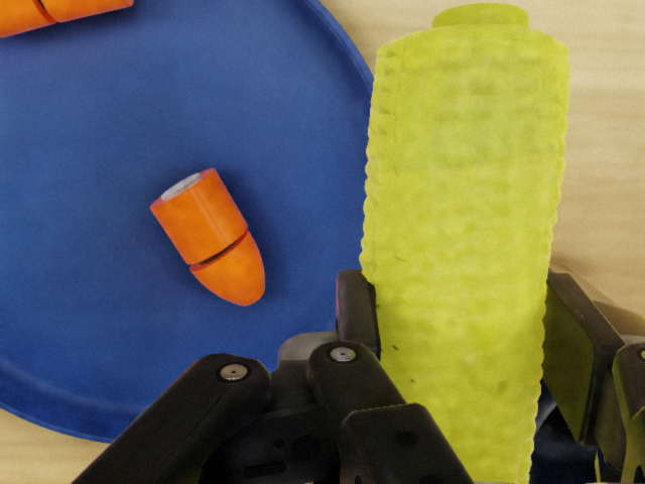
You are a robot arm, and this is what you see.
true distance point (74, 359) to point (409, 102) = 27.5 cm
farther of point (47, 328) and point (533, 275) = point (47, 328)
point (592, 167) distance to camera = 33.7 cm
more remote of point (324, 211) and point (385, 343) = point (324, 211)
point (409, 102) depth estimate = 14.3 cm
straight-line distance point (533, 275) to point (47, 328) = 27.7 cm
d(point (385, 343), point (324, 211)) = 19.0 cm
